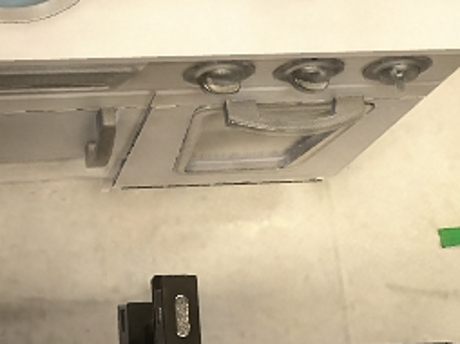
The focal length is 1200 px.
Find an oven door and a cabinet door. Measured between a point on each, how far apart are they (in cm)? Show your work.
Oven door: pixel (210, 136), depth ≈ 114.7 cm
Cabinet door: pixel (38, 136), depth ≈ 106.2 cm
Offset in the image plane ≈ 15.1 cm
Depth offset = 114.7 − 106.2 = 8.5 cm
Distance = √(offset in the image plane² + depth offset²) = √(15.1² + 8.5²) = 17.3 cm
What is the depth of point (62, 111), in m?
1.001
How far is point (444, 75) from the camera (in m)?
1.020
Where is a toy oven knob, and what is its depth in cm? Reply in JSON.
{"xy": [301, 80], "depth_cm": 95.8}
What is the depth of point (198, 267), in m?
1.328
